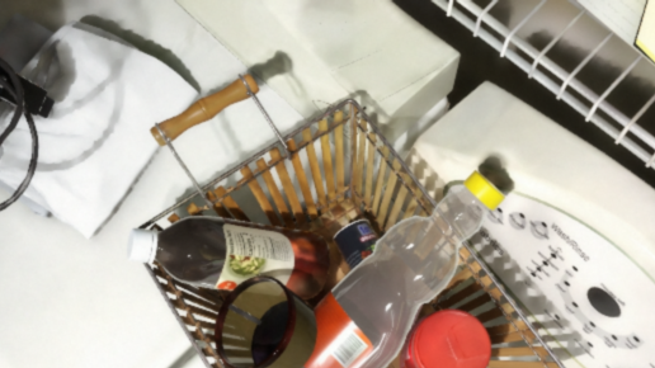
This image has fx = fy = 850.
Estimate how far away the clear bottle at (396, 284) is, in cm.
75.8
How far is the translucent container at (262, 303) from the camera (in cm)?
80.8
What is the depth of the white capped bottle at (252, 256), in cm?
79.2
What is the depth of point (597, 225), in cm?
71.1
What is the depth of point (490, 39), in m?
0.610
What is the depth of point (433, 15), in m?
1.315
